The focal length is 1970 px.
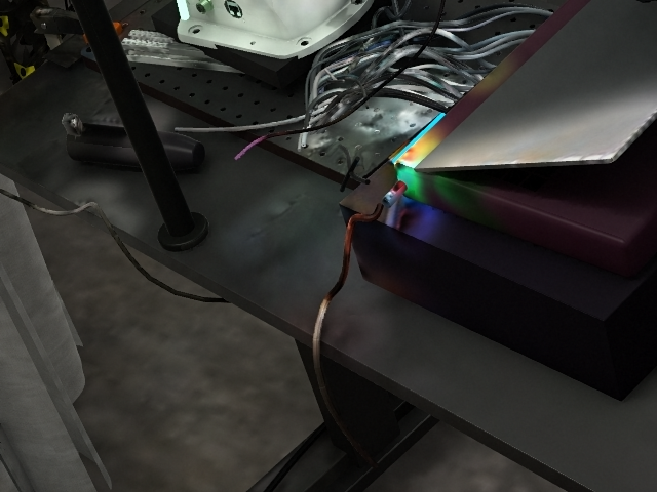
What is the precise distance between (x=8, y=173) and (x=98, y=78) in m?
0.16

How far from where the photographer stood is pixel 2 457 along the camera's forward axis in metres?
2.52

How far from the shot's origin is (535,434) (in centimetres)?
159.1

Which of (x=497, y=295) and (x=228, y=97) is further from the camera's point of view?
(x=228, y=97)

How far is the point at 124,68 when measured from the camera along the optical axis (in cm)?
176.9

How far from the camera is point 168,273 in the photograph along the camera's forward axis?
10.306ft

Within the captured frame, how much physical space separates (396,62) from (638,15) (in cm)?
36.8

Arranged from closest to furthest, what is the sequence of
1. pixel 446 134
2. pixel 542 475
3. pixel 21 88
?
pixel 542 475
pixel 446 134
pixel 21 88

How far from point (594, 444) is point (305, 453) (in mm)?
1084

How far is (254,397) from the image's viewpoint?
288.2 centimetres

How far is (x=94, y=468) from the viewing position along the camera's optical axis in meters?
2.85

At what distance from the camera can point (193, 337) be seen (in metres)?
3.01

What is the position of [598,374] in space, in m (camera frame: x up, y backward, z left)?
(-0.104, -1.591, -0.219)

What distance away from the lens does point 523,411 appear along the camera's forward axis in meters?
1.61

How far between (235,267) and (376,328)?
0.18 metres

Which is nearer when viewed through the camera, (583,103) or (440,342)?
(583,103)

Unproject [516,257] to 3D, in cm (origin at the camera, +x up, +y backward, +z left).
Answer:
(-1.0, -161.6, -15.5)
